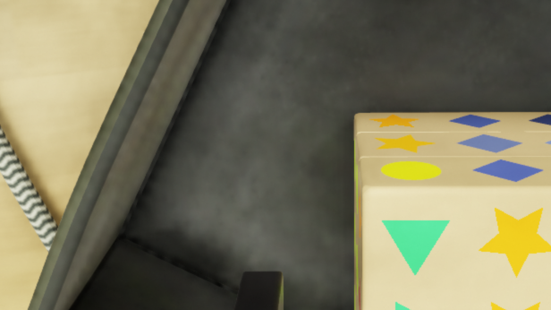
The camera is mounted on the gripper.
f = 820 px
Q: With respect to the gripper, is the surface at (x=201, y=228) located on the left or on the right?
A: left
